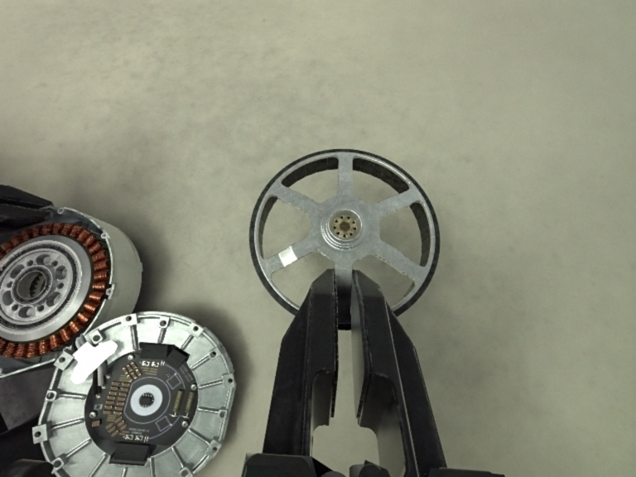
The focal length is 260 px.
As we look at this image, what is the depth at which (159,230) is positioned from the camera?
19.3 centimetres

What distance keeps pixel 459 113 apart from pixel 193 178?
0.221m

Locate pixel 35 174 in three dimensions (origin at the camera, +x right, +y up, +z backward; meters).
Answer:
(-0.230, 0.052, -0.213)

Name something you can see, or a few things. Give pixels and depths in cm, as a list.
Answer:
- silver spoked rotor (344, 238): 11.0 cm

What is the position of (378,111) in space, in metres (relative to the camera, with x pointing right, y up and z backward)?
(0.050, 0.106, -0.218)

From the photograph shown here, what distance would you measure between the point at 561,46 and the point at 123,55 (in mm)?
402

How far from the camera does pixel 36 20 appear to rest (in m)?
0.272

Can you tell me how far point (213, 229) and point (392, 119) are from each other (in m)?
0.167

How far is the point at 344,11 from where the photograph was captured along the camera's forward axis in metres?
0.256

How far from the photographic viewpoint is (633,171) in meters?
0.192

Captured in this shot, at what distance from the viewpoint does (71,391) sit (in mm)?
134

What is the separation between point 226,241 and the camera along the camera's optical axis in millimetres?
188

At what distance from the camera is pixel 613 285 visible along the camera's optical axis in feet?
0.551

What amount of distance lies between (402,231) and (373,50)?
0.176 metres

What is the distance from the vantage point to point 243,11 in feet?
0.861

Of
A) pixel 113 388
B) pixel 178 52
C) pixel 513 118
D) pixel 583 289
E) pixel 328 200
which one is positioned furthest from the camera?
pixel 178 52

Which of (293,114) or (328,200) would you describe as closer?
(328,200)

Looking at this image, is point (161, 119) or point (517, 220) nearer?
point (517, 220)
